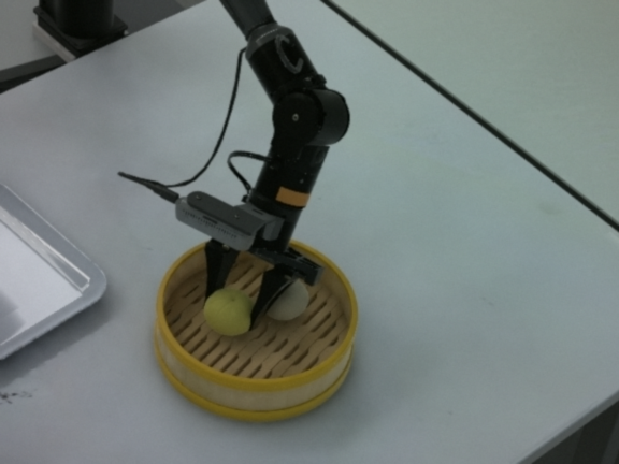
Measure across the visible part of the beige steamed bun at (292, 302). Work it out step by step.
Physical size ≈ 4.4 cm
Edges: (276, 318), (306, 289)
Size in the image = √((306 - 276)² + (318 - 289)²) = 42 px
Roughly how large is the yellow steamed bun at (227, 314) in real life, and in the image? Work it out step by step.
Physical size ≈ 5.0 cm
Edges: (223, 333), (233, 287)
Size in the image = √((233 - 223)² + (333 - 287)²) = 47 px
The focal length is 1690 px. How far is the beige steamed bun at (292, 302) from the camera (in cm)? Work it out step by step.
Depth = focal length · physical size / size in the image = 1690 · 4.4 / 42 = 177.0 cm
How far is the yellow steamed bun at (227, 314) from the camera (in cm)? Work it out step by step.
Depth = focal length · physical size / size in the image = 1690 · 5.0 / 47 = 179.8 cm
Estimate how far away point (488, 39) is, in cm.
224.4
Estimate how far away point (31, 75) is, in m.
2.135
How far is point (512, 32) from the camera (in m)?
2.261
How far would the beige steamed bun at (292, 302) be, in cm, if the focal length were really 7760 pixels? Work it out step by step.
Depth = focal length · physical size / size in the image = 7760 · 4.4 / 42 = 813.0 cm
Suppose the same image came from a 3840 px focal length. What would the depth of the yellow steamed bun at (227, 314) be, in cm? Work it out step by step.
Depth = focal length · physical size / size in the image = 3840 · 5.0 / 47 = 408.5 cm
